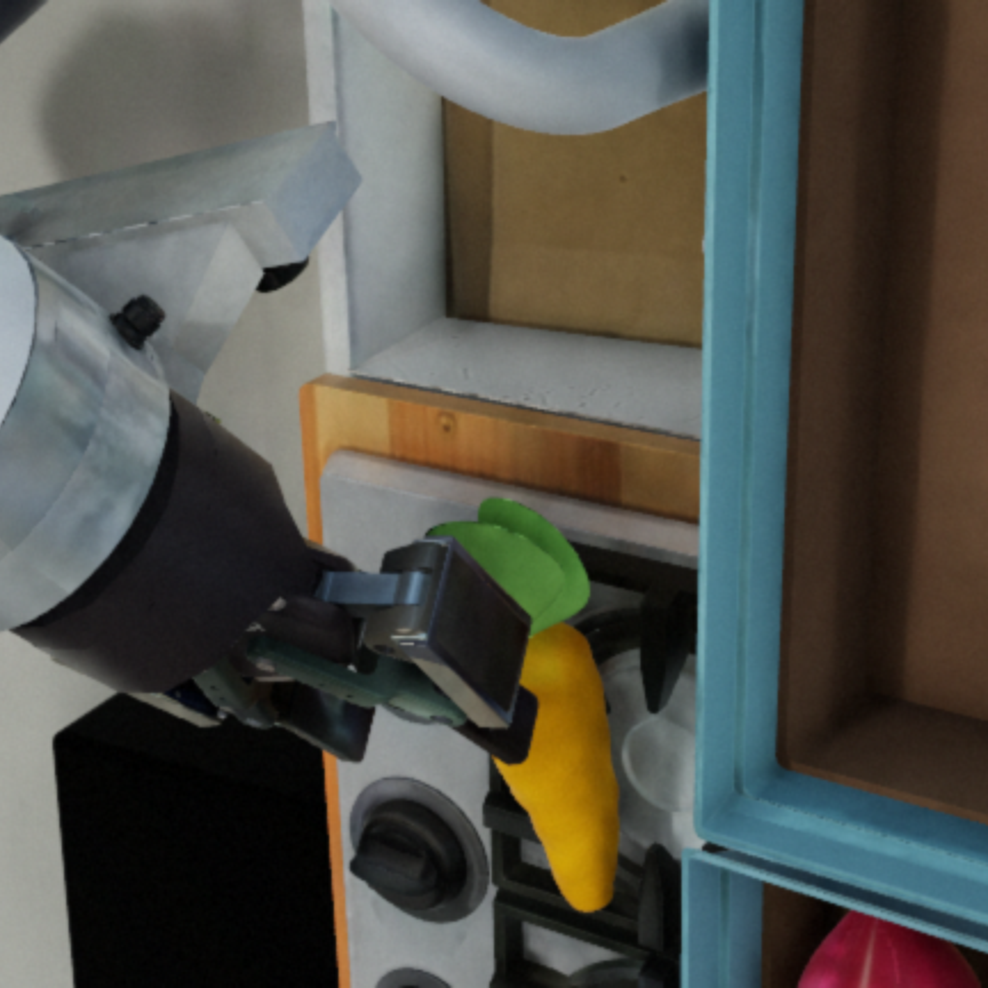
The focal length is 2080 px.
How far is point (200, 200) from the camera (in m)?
0.529
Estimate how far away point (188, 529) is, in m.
0.509
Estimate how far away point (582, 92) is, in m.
0.416
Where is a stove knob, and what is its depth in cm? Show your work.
Position in the image: (401, 835)
Opposite edges: (361, 831), (466, 883)
Size in the image = sqrt((466 - 361)**2 + (883 - 831)**2) = 117 px
Real size ~ 4.2 cm
Depth = focal length * real size / size in the image = 2080 * 4.2 / 117 = 74.7 cm
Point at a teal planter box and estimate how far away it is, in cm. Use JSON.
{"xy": [957, 563], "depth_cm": 50.2}
